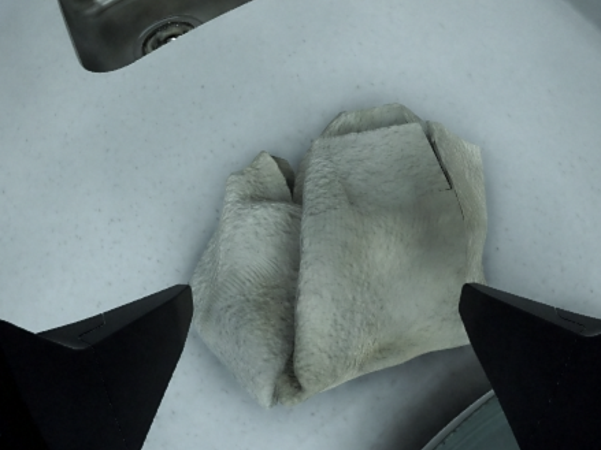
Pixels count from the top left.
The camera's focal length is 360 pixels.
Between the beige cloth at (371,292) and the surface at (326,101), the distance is 5.2 in.
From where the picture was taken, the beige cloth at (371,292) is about 6.0 in away.
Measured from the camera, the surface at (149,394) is 3.1 in away.
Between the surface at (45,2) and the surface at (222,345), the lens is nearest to the surface at (222,345).
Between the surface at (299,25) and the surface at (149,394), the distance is 10.5 in.
